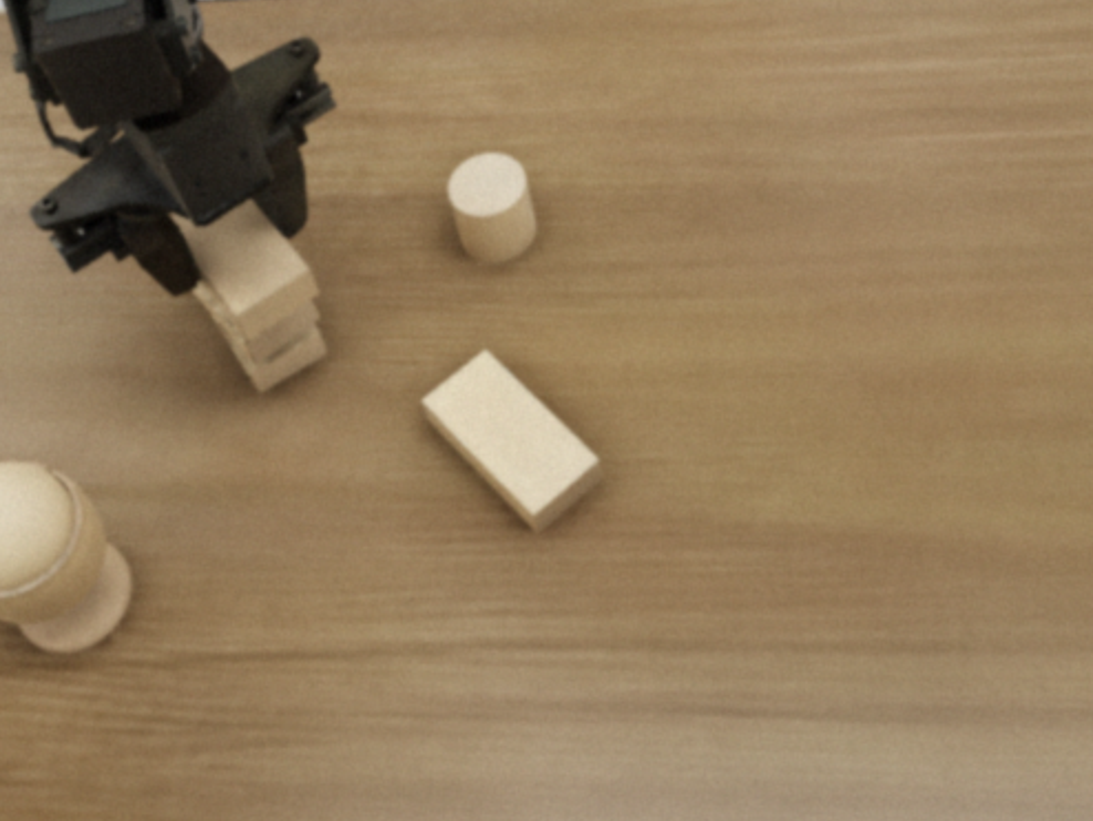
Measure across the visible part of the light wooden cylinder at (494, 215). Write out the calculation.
Real size ~ 4.1 cm
Opposite edges: (479, 155), (506, 261)
Size in the image = sqrt((506 - 479)**2 + (261 - 155)**2) = 109 px
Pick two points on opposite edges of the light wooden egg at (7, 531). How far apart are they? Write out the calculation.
Real size ~ 3.9 cm
Opposite edges: (7, 463), (7, 590)
Size in the image = 590 - 463 = 127 px
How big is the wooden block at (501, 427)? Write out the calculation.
Real size ~ 6.2 cm
Opposite edges: (452, 376), (573, 502)
Size in the image = sqrt((573 - 452)**2 + (502 - 376)**2) = 175 px
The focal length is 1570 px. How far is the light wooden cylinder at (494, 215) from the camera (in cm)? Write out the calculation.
Depth = focal length * real size / size in the image = 1570 * 4.1 / 109 = 59.1 cm
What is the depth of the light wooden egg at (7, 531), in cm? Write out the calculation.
Depth = focal length * real size / size in the image = 1570 * 3.9 / 127 = 48.2 cm
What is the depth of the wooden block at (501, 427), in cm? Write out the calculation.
Depth = focal length * real size / size in the image = 1570 * 6.2 / 175 = 55.6 cm
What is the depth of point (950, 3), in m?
0.619
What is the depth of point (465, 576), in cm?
52.3
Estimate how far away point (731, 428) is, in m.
0.536
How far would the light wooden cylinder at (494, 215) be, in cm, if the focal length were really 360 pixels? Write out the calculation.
Depth = focal length * real size / size in the image = 360 * 4.1 / 109 = 13.5 cm
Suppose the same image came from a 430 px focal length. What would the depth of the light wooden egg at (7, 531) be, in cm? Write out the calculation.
Depth = focal length * real size / size in the image = 430 * 3.9 / 127 = 13.2 cm
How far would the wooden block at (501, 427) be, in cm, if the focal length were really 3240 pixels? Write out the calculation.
Depth = focal length * real size / size in the image = 3240 * 6.2 / 175 = 114.8 cm
